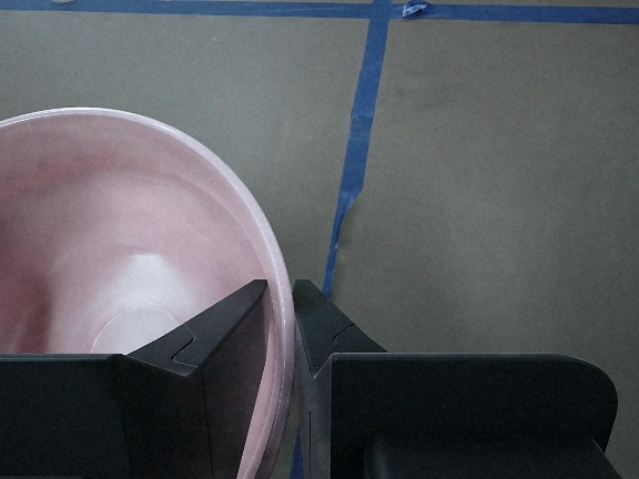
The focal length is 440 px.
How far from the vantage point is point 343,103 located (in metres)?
0.211

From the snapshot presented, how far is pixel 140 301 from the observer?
148mm

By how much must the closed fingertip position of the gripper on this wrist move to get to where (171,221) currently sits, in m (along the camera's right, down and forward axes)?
(-0.037, -0.022, 0.024)

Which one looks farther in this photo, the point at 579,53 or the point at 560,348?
the point at 579,53

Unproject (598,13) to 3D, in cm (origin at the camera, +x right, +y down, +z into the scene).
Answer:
(13.1, -10.6, 20.9)

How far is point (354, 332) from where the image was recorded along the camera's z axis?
0.079 metres

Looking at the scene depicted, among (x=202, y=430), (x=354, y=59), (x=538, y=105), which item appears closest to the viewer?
(x=202, y=430)

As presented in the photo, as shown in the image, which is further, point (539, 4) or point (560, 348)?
point (539, 4)

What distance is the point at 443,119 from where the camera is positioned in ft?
0.661

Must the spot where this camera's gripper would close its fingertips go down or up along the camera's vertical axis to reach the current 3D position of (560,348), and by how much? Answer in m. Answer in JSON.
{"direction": "down", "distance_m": 0.024}

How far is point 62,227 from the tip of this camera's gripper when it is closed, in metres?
0.078

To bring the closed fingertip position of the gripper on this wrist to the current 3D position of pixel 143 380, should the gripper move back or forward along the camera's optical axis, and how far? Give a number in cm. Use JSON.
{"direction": "back", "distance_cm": 6.9}

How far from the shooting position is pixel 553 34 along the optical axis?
0.208 m

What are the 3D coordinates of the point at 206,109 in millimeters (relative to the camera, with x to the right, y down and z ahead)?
(-56, -65, 220)

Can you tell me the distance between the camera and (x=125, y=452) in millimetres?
46

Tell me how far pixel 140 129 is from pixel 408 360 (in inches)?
3.67

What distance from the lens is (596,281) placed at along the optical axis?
6.71 inches

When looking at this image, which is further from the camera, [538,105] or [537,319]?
[538,105]

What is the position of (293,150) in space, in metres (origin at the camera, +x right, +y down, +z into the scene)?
(-0.012, -0.042, 0.206)

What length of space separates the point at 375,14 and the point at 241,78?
0.247 feet

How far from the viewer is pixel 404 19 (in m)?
0.222

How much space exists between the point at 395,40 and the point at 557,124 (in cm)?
8.6

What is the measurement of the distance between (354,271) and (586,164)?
107mm

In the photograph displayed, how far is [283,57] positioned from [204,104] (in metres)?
0.047

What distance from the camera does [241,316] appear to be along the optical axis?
0.087 meters

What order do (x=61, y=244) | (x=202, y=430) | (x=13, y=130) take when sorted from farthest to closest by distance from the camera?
1. (x=61, y=244)
2. (x=13, y=130)
3. (x=202, y=430)
